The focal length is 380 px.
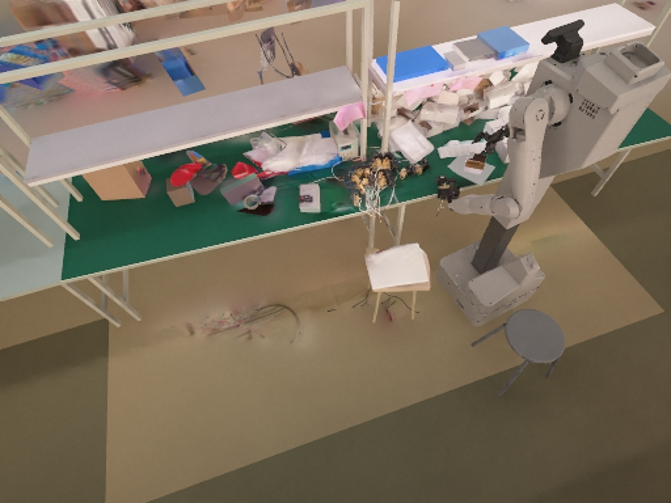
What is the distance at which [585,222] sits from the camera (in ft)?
10.152

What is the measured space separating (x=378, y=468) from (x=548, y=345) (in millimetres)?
1197

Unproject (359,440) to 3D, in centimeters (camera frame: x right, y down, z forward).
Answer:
(14.7, 114.6, 227.5)

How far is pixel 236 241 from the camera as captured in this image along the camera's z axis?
7.267 ft

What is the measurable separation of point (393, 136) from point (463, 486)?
213.3 centimetres

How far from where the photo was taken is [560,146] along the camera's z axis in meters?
1.576

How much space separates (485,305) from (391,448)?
1.041 metres

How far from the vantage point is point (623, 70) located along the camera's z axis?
1.269 meters

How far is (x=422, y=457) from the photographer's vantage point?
7.243 feet

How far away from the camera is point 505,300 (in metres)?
2.387

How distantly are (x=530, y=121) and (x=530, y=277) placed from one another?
108.9 centimetres

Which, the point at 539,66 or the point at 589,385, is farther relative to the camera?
the point at 589,385

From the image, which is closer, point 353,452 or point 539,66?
point 539,66

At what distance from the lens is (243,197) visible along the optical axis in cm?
236.7

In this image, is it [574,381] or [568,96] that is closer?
[568,96]

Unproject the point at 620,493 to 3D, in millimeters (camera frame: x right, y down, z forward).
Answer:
(1565, 1327, 2064)

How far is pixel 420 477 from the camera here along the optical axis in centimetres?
215.4
